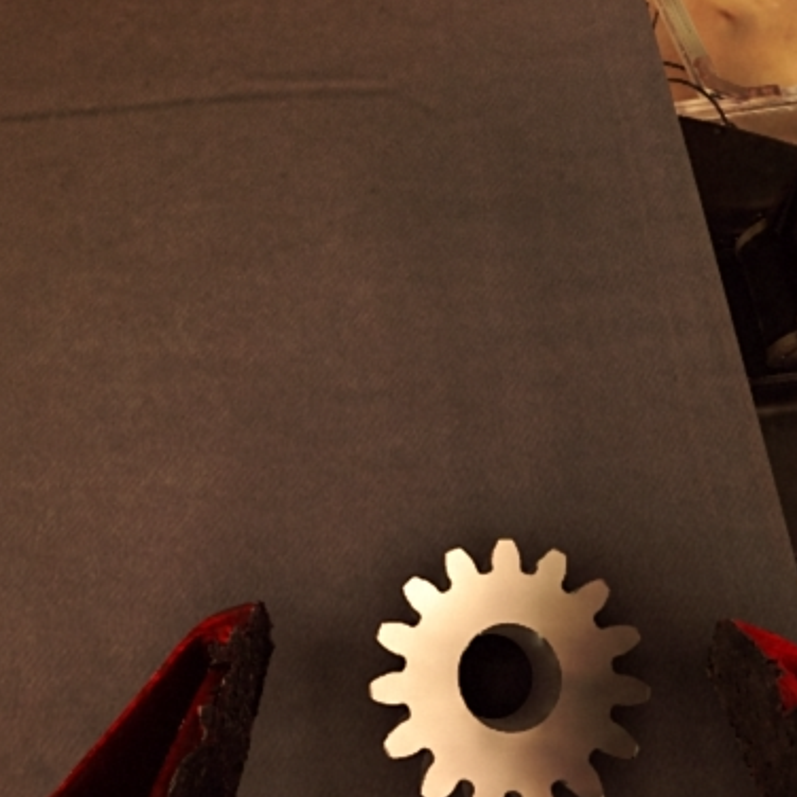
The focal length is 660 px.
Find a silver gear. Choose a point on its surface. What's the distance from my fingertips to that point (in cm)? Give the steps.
Where the fingertips would meet: pixel (493, 651), depth ≈ 10.2 cm
Silver gear: pixel (439, 706), depth ≈ 9.9 cm
Forward = object depth - fingertip depth = 9.9 - 10.2 = -0.3 cm
Right of the fingertips ≈ -0.8 cm
Down from the fingertips ≈ 0.8 cm
Total distance = √(forward² + right² + down²) = √((-0.3)² + (-0.8)² + 0.8²) = 1.2 cm
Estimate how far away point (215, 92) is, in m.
0.166
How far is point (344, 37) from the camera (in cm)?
17.1
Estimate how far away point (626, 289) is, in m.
0.150
